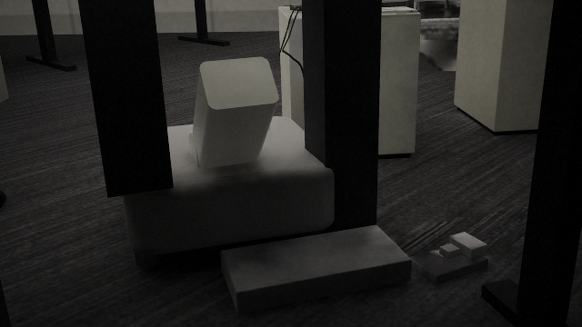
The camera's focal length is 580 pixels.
- How far does the camera sit from the point at (392, 232)? Answer in m.
= 1.53
- Say the depth of the flat grey box near (275, 279). Answer in m.
= 1.23
- Pick the farther one: the point at (516, 32) or the point at (239, 322).
= point at (516, 32)
- Under 4 m from the camera, the point at (67, 182)? Answer yes or no.
= Yes.
- I want to know how far the point at (514, 240) is from the camera. Answer in m.
= 1.48
